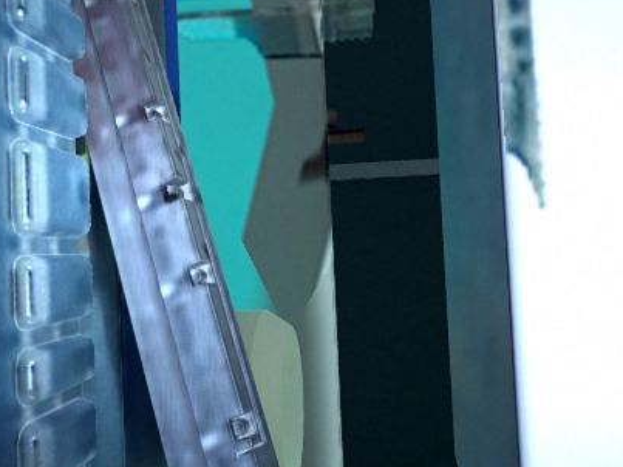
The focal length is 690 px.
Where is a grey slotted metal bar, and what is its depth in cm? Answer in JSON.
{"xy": [124, 124], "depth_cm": 16.8}
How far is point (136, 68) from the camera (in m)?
0.170
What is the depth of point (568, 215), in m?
0.101
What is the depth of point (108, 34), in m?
0.173
